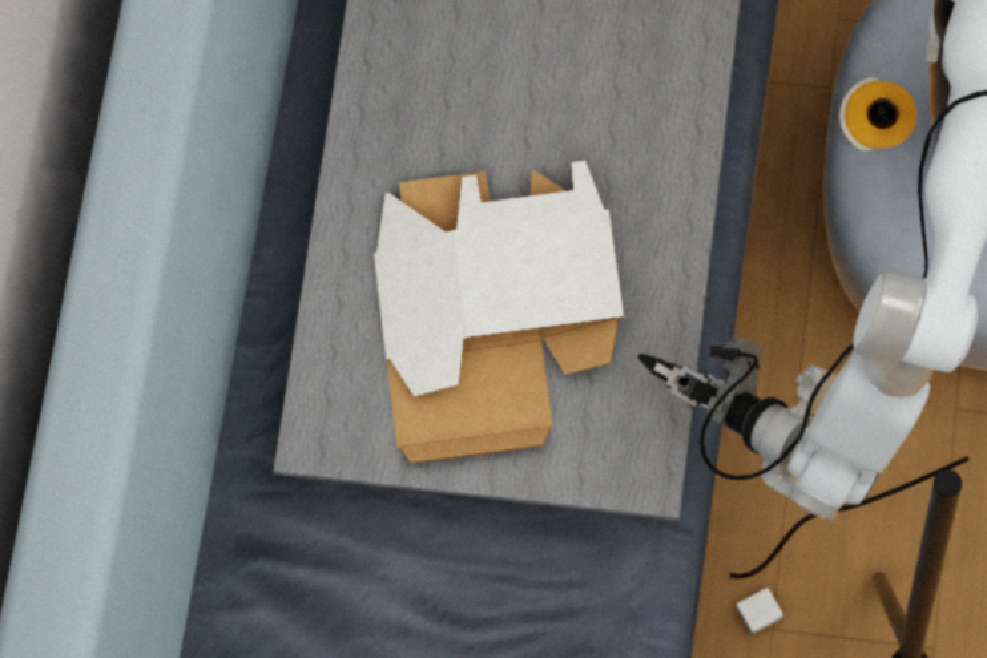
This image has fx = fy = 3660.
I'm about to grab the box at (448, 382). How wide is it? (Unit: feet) 1.0
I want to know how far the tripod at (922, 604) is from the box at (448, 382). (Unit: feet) 2.4
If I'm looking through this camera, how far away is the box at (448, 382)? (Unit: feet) 14.7
